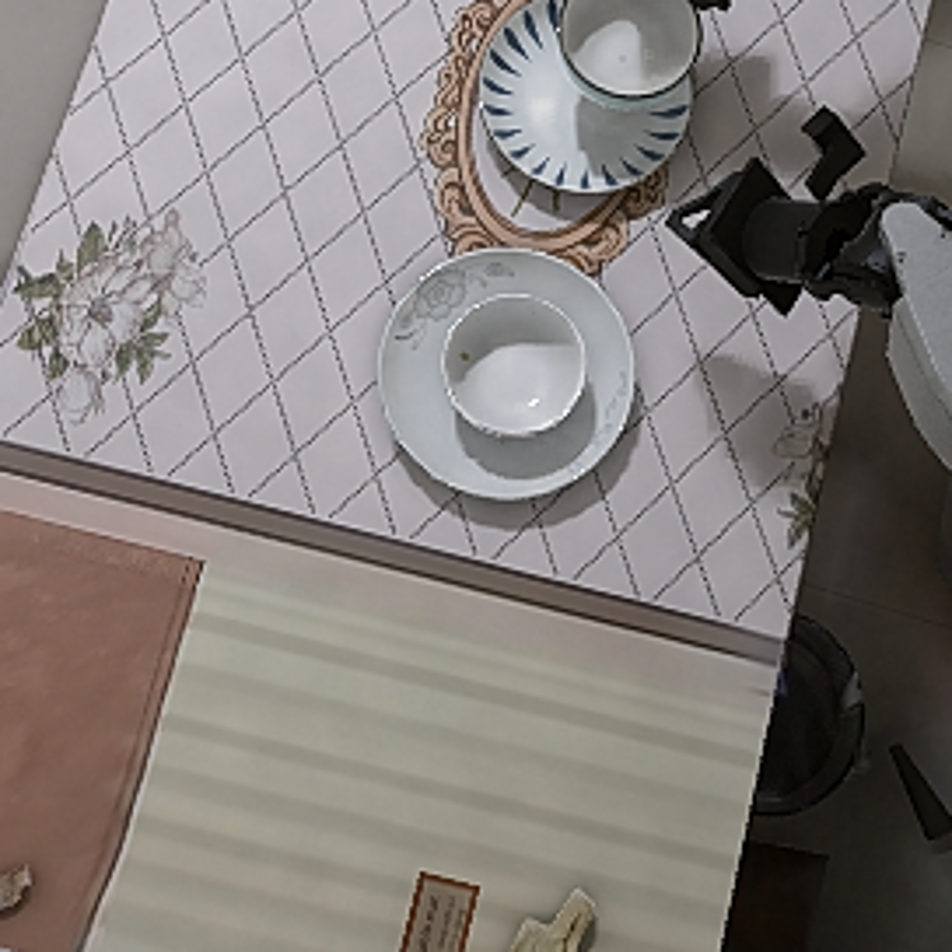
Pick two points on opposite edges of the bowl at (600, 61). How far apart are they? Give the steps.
Physical span ≈ 11.8 cm
Opposite edges: (560, 7), (692, 73)
Span in pixels = √((692 - 560)² + (73 - 7)²) = 148 px
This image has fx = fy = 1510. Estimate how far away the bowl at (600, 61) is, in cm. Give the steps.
Distance from the camera = focal length · physical span / span in pixels = 1510 · 11.8 / 148 = 120.4 cm
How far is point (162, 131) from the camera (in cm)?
128.6
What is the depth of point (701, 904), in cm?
120.3
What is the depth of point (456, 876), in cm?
119.5
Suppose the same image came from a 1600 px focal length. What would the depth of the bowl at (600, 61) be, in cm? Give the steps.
Distance from the camera = focal length · physical span / span in pixels = 1600 · 11.8 / 148 = 127.6 cm
